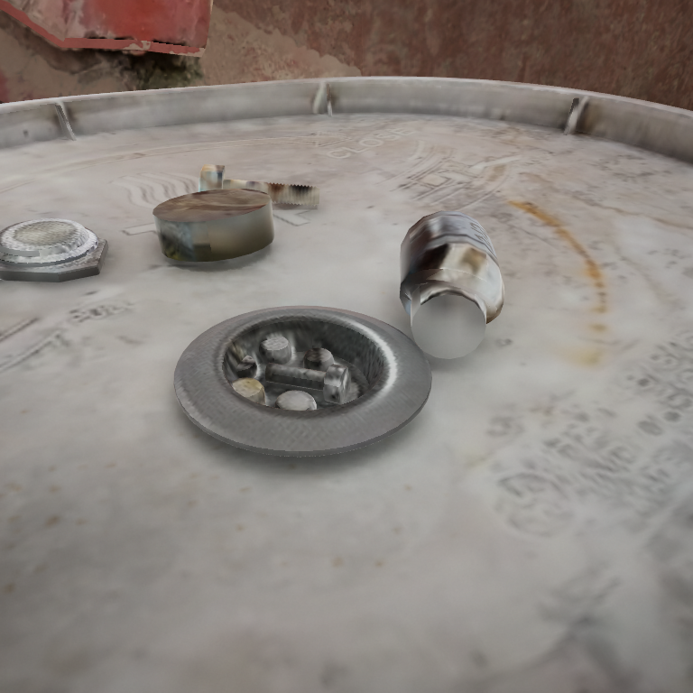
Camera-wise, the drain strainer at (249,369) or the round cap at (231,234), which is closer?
The drain strainer.
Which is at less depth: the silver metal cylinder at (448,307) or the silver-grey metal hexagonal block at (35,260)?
The silver metal cylinder.
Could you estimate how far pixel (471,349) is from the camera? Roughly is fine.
~7 in.
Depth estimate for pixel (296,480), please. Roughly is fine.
~6 in.
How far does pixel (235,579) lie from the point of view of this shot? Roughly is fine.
~5 in.
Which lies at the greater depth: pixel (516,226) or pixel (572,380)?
Pixel (516,226).
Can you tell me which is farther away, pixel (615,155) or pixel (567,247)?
Pixel (615,155).
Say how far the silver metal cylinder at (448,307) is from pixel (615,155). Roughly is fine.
~8 in.
